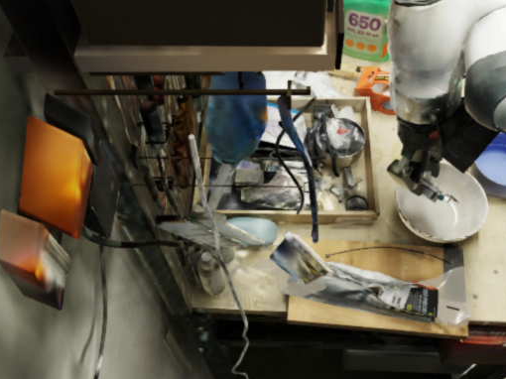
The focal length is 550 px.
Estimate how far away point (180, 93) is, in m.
0.398
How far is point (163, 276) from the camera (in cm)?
71.3
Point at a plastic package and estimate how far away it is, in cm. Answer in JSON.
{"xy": [405, 295], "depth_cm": 78.7}
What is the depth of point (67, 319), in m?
0.502
